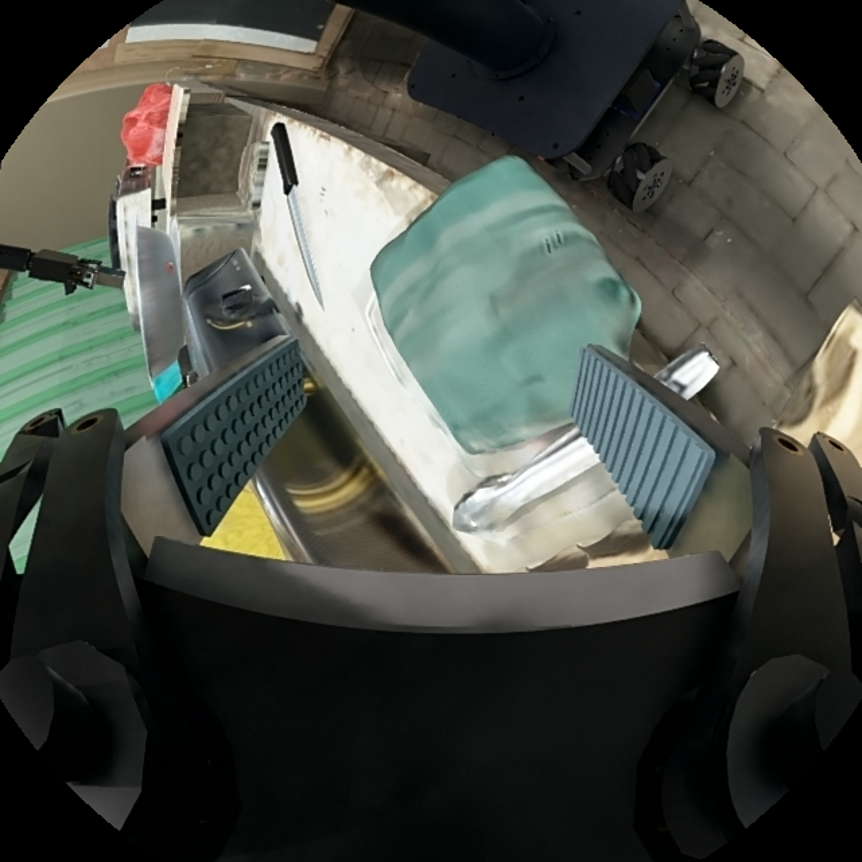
Could you estimate how far the silver kitchen knife is from the fingertips of the gripper? (Unit: inches) Just the number.
Answer:
12.9
Relative move from jaws to the green cloth towel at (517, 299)? (Unit: inches)
Answer:
1.4 right; 0.6 up; 2.1 forward
what's the in-plane offset to point (574, 453) from the tool tip's line
(Unit: inches)
Answer:
2.6 right; 2.1 down
how much further forward from the fingertips to point (439, 216)
(Unit: inches) Just the number.
Answer:
4.1
Forward gap along the gripper's pointing direction between gripper tips and point (574, 453)? (Unit: inches) Just the number.
Answer:
1.2
Gripper needs to face point (313, 484). What's the shift across and up/down? (Unit: inches)
Answer:
4.2 left; 5.7 down
What's the forward offset of point (313, 484) from the fingertips along the tool axis? (Unit: inches) Just the number.
Answer:
4.7
